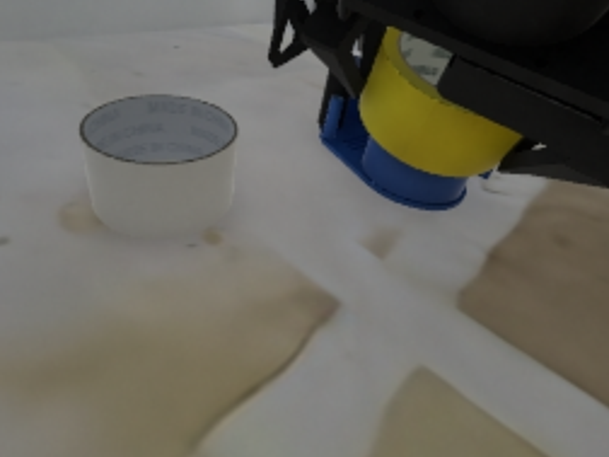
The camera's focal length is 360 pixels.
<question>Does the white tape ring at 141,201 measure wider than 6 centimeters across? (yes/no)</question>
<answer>Yes</answer>
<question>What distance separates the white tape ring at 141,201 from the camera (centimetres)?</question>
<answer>17.2</answer>
